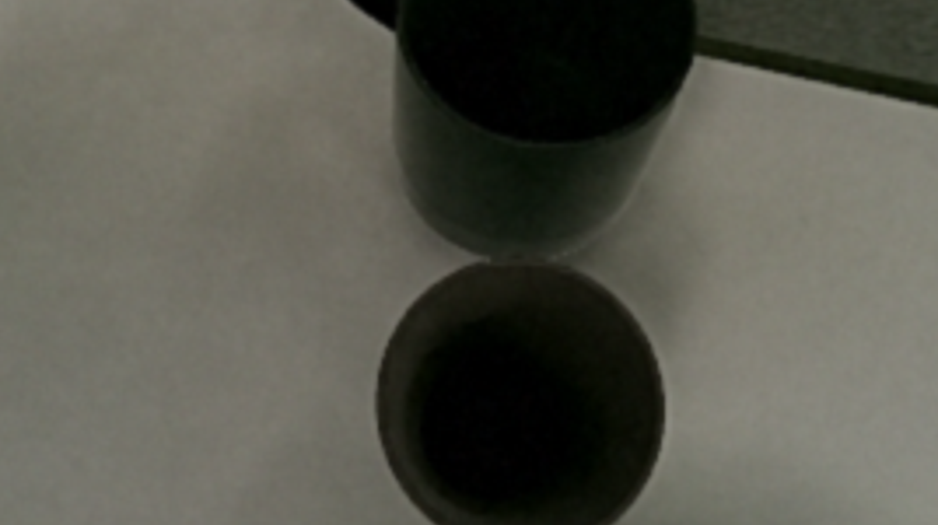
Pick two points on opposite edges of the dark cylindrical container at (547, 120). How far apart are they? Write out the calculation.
Real size ≈ 11.5 cm
Edge pixels: (392, 107), (695, 9)
Size in the image = √((695 - 392)² + (107 - 9)²) = 318 px
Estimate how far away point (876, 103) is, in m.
0.402
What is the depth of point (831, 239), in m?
0.375
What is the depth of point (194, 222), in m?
0.373
